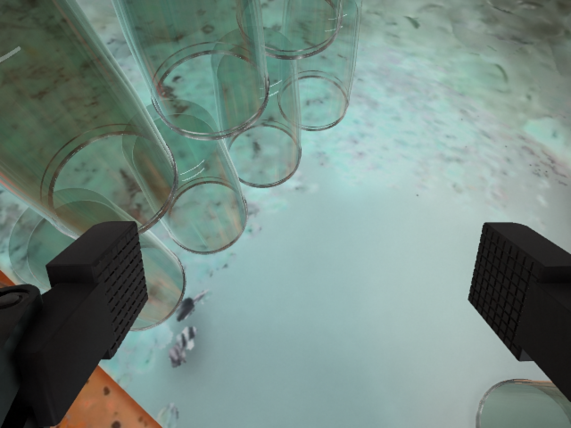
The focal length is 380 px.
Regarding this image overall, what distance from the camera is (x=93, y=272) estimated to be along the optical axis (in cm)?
5.8

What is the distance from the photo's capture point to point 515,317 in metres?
0.065

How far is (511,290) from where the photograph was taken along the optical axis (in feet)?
0.215

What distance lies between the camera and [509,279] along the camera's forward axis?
67mm

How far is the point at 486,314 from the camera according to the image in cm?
7.4

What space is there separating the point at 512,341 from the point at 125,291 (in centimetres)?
7.0

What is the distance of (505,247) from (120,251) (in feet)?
0.226

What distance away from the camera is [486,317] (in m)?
0.074

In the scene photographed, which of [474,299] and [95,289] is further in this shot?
[474,299]

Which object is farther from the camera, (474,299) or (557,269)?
(474,299)

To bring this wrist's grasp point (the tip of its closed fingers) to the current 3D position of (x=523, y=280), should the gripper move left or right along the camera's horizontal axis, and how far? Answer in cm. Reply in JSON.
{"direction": "right", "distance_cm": 3.5}

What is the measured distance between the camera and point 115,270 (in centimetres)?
6.5

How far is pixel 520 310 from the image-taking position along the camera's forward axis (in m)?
0.064

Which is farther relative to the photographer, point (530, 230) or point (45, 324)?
point (530, 230)

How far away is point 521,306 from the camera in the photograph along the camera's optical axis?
0.208ft

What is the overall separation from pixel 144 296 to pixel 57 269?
0.023 m

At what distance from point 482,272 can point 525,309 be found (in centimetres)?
1.4

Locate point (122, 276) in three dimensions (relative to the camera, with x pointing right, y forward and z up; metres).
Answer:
(-0.029, 0.068, -0.011)

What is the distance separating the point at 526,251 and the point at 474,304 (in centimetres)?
2.0

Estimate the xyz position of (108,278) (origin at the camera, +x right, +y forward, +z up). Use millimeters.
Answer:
(-29, 63, -11)

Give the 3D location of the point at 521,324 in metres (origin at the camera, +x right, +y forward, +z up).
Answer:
(0.039, 0.063, -0.018)

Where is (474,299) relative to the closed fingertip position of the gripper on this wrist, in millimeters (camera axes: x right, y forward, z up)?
(34, 2, -7)

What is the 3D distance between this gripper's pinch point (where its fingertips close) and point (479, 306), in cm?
3.5
